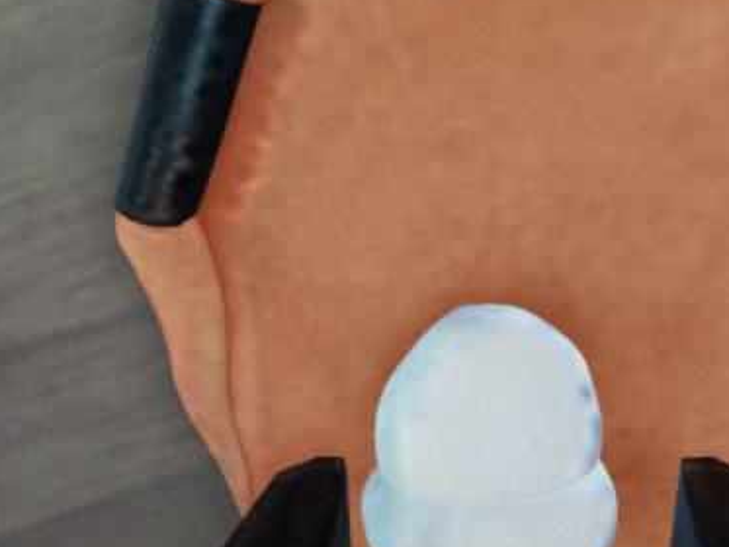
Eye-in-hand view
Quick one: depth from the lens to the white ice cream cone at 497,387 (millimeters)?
about 108 millimeters
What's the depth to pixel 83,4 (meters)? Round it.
about 0.13 meters
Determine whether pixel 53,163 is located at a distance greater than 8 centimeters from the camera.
yes
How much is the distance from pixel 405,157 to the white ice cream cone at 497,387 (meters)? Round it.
about 0.04 meters
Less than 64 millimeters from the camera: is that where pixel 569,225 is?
no
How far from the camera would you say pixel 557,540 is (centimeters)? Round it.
about 11 centimeters
